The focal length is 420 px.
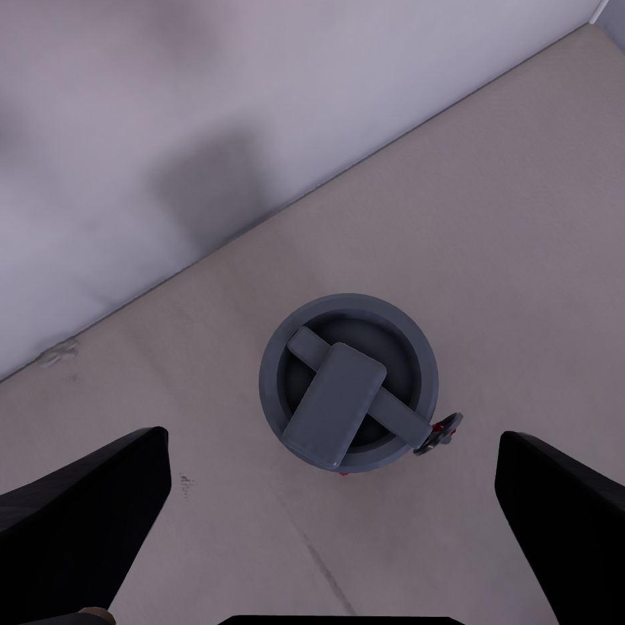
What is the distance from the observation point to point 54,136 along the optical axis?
0.196 meters

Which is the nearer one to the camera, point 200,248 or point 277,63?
point 277,63

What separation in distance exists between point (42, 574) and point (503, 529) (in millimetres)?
298

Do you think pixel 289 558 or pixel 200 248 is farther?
pixel 200 248

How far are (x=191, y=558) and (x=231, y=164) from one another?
266mm

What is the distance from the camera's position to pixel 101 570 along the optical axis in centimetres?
9.0

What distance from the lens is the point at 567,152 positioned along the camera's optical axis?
0.354 metres

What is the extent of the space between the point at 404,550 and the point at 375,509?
1.33 inches

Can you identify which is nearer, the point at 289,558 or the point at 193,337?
the point at 289,558

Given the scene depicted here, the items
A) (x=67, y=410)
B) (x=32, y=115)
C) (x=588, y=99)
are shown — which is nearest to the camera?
(x=32, y=115)

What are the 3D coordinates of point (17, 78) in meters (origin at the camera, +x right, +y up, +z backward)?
(-0.107, 0.085, -0.169)

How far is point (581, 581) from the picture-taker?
7.7 centimetres

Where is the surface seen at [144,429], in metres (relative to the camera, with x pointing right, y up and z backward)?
(-0.045, -0.032, -0.117)

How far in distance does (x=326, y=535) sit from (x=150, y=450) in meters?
0.222

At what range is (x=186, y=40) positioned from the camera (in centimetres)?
19.2

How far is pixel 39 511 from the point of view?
0.074 m

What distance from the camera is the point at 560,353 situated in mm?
310

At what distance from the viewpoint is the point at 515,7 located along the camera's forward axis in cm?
30.7

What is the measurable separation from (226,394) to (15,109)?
0.672 ft

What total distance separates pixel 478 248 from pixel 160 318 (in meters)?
0.258

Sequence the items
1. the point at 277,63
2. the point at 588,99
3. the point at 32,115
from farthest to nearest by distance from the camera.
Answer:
the point at 588,99
the point at 277,63
the point at 32,115

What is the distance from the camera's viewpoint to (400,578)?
0.277 metres

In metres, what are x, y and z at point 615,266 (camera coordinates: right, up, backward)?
(0.246, 0.037, -0.326)
